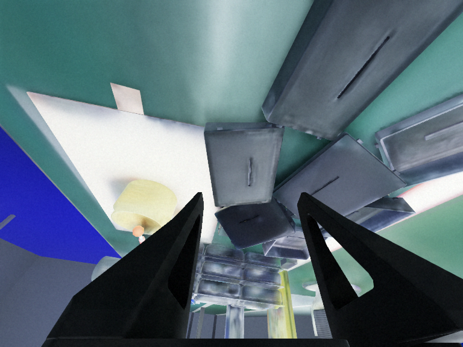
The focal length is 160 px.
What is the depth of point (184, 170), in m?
0.157
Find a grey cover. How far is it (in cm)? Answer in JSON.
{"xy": [239, 146], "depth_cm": 11.3}
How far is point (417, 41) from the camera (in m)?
0.071
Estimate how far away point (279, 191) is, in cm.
14.8
